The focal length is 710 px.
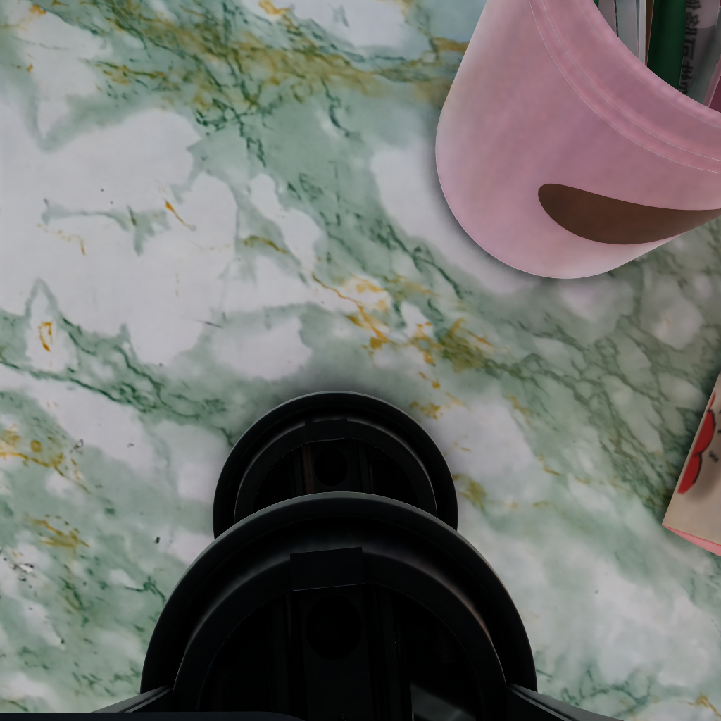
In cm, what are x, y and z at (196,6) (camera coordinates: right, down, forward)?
(-6.9, -14.9, 29.8)

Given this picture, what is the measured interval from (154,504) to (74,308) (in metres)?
0.09

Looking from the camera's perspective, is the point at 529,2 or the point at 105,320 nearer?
the point at 529,2

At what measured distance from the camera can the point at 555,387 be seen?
0.29 m

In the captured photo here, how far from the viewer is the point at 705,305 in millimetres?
299

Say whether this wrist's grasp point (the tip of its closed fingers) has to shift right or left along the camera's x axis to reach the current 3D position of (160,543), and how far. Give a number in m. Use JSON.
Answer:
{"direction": "left", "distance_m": 0.075}

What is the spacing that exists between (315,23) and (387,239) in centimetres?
9.7

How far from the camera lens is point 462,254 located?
296 millimetres

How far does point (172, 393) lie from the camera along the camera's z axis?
289 mm

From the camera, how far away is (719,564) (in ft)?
0.96

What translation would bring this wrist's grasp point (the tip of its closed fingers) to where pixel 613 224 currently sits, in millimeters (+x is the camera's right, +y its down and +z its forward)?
(81, -114, 61)

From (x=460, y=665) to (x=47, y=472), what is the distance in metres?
0.20

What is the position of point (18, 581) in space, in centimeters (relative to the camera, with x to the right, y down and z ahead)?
(-13.6, 8.8, 28.2)

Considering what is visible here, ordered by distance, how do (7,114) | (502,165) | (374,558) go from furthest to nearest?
(7,114)
(502,165)
(374,558)

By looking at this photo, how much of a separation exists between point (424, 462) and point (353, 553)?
0.13 m

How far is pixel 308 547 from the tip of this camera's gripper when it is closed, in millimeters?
33

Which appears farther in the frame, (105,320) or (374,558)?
(105,320)

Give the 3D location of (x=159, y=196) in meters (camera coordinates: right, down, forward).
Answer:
(-0.083, -0.068, 0.293)

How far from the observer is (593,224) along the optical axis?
217 mm

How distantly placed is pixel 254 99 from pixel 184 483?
16.1 centimetres

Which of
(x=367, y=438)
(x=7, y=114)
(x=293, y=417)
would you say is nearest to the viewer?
(x=367, y=438)

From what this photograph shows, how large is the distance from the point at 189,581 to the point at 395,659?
0.05 meters

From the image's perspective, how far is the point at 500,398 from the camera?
0.964ft

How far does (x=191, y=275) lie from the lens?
0.957 ft

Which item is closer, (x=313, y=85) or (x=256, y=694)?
(x=256, y=694)

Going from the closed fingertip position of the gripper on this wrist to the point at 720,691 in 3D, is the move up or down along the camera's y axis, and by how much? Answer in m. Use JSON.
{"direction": "down", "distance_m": 0.062}

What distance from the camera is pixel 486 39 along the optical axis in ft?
0.67
